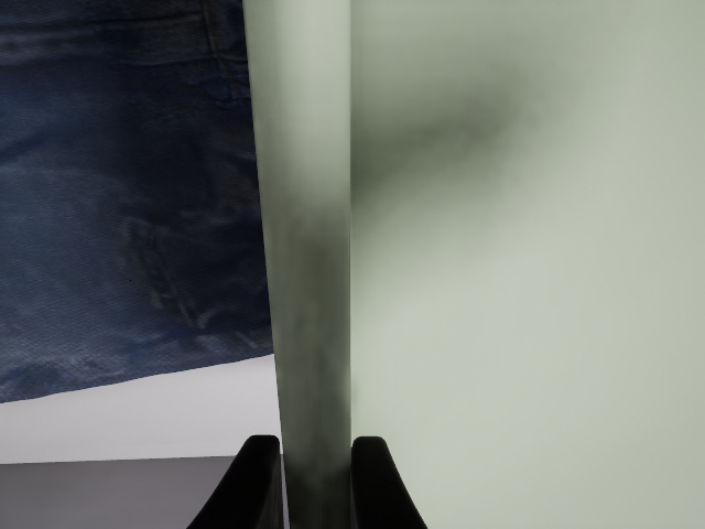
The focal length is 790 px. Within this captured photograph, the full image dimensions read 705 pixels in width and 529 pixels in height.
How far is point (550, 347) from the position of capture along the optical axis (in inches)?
5.80

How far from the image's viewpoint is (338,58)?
70mm

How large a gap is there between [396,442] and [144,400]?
0.297 m

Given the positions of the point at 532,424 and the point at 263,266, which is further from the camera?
the point at 263,266

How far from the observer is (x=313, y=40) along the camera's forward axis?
67 millimetres

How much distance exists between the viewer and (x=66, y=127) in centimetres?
27.7

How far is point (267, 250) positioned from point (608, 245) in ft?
0.247

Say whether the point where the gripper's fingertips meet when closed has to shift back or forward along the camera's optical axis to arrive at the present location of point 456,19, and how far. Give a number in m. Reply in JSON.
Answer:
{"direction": "back", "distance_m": 0.028}

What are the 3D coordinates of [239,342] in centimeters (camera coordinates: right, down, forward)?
(-5.2, 3.6, 36.9)

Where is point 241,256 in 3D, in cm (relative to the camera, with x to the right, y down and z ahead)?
(-4.5, -0.3, 32.6)

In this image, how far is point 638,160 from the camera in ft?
0.420

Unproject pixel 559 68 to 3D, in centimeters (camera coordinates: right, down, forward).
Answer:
(2.8, -2.6, 10.7)

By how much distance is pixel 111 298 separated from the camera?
34.9 cm

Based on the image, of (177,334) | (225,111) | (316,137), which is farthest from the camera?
(177,334)

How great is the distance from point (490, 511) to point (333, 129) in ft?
0.411

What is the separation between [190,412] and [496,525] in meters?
0.267

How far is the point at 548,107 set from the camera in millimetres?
110

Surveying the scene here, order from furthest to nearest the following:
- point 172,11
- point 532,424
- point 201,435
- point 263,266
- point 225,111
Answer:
point 201,435 > point 263,266 > point 225,111 > point 172,11 > point 532,424

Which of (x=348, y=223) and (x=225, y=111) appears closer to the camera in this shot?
(x=348, y=223)

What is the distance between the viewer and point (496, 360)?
0.140 metres

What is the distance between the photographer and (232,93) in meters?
0.264

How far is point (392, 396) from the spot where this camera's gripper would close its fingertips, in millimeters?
19

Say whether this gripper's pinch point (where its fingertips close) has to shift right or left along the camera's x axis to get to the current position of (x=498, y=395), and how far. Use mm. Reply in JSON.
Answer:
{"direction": "right", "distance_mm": 32}

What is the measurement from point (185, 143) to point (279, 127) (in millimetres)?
215

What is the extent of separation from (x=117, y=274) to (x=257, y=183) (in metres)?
0.085

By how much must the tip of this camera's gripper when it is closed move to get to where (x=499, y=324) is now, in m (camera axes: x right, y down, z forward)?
(0.030, -0.023, 0.013)
